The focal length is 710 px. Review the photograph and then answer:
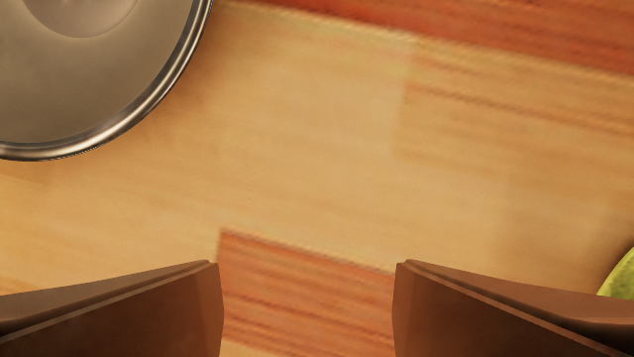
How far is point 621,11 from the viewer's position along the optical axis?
0.523 ft

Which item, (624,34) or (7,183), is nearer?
(624,34)

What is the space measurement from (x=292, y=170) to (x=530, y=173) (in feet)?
0.191

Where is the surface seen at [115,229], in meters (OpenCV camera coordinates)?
(-0.055, 0.014, 0.194)

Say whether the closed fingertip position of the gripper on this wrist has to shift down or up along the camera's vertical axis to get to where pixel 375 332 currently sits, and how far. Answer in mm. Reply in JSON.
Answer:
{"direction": "down", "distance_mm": 24}

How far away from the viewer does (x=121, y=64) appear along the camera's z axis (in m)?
0.183

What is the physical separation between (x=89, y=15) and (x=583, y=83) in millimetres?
124

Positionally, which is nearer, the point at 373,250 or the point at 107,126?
the point at 107,126

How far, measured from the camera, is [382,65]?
172 mm

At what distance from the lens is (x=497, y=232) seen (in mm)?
172

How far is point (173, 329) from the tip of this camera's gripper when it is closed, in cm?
3.4

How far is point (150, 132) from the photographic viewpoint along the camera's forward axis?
0.617 ft

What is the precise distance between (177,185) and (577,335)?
6.25 inches

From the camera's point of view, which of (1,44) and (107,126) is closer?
(107,126)

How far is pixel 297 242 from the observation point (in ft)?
0.603

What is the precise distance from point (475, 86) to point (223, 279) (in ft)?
0.269

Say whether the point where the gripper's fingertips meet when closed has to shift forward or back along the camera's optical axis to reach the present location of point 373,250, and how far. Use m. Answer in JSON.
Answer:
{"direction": "forward", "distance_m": 0.075}

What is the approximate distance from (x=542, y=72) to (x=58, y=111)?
0.388 feet

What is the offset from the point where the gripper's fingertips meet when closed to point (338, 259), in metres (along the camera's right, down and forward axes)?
(0.007, 0.005, 0.078)

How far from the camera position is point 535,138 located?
16.7 centimetres

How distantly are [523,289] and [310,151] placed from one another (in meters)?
0.124

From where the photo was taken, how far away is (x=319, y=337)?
186mm

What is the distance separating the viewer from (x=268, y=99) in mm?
180

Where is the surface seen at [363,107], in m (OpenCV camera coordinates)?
(0.011, -0.017, 0.175)

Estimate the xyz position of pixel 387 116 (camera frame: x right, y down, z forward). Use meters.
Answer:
(0.017, -0.015, 0.174)
